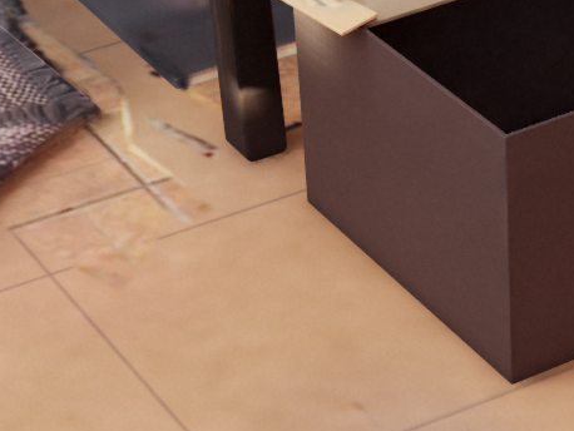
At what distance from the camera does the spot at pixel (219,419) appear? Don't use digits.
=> two hundred forty-two centimetres
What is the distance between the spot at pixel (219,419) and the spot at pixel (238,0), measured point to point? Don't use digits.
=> fifty-three centimetres
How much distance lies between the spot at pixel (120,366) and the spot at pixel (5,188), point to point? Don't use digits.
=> forty centimetres
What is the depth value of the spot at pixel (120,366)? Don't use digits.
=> two hundred fifty-one centimetres
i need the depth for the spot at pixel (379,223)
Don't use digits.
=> two hundred sixty centimetres
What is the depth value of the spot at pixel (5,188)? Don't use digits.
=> two hundred eighty-three centimetres
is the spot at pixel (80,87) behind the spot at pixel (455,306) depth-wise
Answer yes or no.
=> yes
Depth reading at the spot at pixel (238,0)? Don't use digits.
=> two hundred seventy-three centimetres
